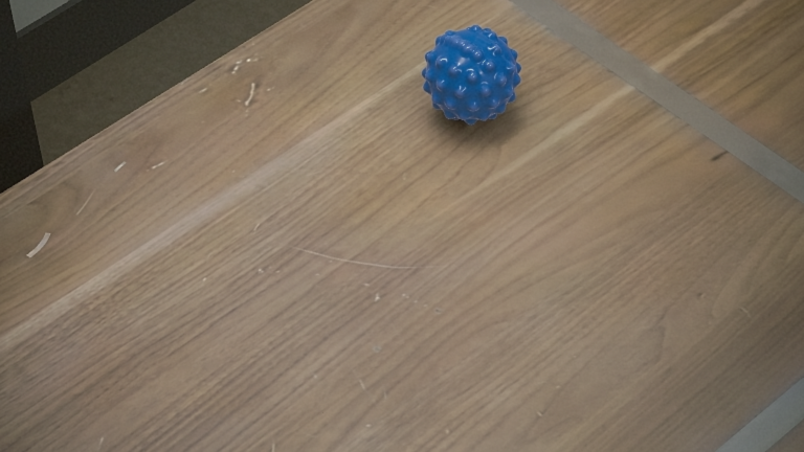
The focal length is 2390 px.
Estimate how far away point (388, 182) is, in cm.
147.8
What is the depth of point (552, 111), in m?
1.52
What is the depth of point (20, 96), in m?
1.82
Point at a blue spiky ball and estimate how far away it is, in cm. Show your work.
Position in the image: (459, 73)
Opposite edges: (423, 84), (520, 65)
Size in pixels = sqrt((520 - 423)^2 + (84 - 65)^2) = 99 px
True size: about 6.2 cm
Distance from the camera = focal length * true size / size in pixels = 2390 * 6.2 / 99 = 149.7 cm
